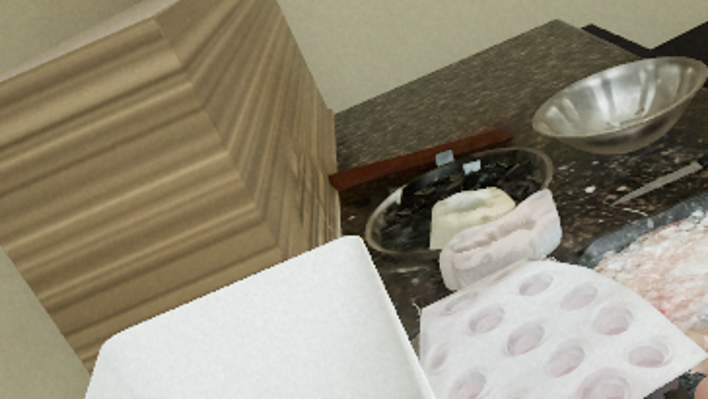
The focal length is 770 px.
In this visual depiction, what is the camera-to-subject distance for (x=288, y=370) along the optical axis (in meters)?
0.740

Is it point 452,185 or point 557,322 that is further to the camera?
point 452,185

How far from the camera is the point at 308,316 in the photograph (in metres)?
0.725

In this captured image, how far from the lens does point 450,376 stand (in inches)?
27.45

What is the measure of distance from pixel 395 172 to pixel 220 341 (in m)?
0.625

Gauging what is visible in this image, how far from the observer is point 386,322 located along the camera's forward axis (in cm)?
72.2

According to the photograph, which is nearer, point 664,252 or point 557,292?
point 557,292

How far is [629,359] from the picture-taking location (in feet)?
1.987

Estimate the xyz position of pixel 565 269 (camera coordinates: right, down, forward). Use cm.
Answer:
(20.8, 6.9, 74.0)

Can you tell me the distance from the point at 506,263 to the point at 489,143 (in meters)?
0.406

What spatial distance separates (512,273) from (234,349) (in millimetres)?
290

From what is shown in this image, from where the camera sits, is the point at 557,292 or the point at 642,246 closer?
the point at 557,292

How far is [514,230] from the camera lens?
877 millimetres

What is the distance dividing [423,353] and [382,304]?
72mm

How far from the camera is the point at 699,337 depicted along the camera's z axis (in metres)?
0.624

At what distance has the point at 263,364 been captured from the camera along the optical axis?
2.423 feet

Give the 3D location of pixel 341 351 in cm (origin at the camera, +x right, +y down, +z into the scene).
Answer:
(-1.1, 14.4, 73.5)
